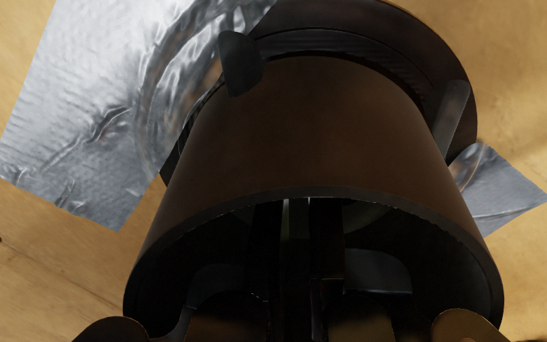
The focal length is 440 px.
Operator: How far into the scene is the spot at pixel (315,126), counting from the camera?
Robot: 0.086 meters
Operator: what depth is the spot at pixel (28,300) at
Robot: 0.209 meters
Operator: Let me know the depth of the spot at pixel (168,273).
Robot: 0.115 meters
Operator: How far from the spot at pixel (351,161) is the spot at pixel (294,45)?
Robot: 0.052 meters
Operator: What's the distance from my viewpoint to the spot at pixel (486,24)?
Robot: 0.117 meters
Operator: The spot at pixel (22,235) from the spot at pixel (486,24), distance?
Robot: 0.183 meters
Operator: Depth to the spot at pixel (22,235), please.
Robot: 0.181 meters
